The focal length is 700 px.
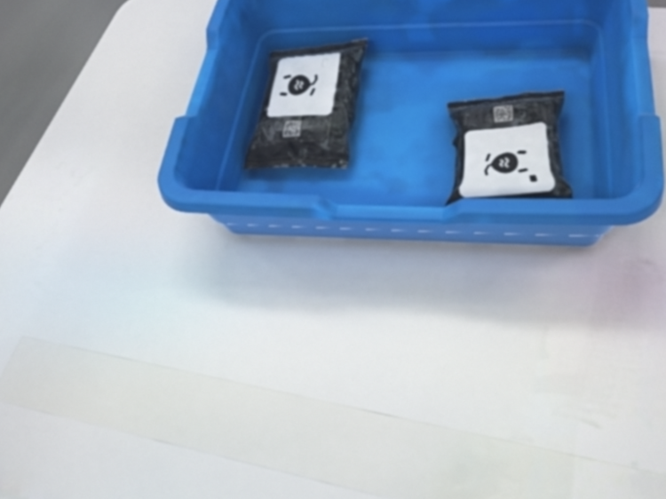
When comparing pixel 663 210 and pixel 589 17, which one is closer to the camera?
pixel 663 210

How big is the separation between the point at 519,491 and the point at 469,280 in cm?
14.2

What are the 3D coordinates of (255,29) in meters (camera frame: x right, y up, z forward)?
(-0.066, 0.187, 0.599)

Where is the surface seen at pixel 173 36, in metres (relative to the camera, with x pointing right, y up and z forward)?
(-0.152, 0.203, 0.673)

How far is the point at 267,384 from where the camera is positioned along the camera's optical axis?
0.468m

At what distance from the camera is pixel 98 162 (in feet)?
1.975

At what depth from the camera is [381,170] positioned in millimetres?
542

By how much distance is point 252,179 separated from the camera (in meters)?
0.559

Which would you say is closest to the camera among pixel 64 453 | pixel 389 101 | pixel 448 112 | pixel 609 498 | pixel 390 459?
pixel 609 498

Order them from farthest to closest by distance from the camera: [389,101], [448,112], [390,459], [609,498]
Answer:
[389,101]
[448,112]
[390,459]
[609,498]

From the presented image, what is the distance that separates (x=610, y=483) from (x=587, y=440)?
2.6cm

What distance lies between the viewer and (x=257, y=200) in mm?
450

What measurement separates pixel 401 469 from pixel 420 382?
0.184 feet

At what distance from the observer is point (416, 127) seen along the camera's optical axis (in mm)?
559

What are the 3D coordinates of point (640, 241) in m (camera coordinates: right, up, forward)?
(0.208, 0.006, 0.476)

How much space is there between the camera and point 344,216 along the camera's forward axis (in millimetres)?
444

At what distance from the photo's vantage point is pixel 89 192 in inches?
23.07

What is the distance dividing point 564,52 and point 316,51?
0.204 m

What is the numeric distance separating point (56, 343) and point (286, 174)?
0.697ft

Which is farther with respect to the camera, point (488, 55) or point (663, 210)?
point (488, 55)

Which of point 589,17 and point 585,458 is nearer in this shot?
point 585,458

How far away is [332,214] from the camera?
44.5 centimetres

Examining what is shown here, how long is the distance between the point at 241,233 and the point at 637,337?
0.923ft
